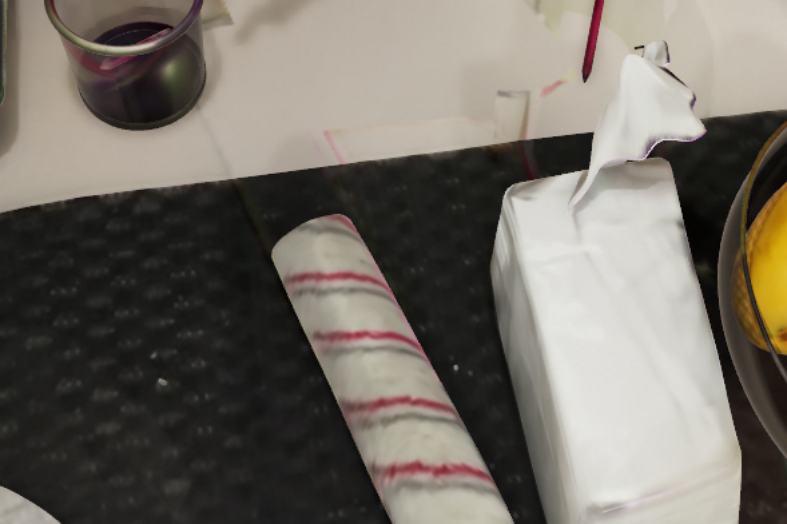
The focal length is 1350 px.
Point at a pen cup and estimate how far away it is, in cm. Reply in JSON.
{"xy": [98, 30], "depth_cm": 88.8}
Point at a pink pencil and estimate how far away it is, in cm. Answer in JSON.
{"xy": [587, 70], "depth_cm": 94.4}
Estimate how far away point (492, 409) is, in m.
0.805
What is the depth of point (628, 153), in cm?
76.4
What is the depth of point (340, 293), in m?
0.770
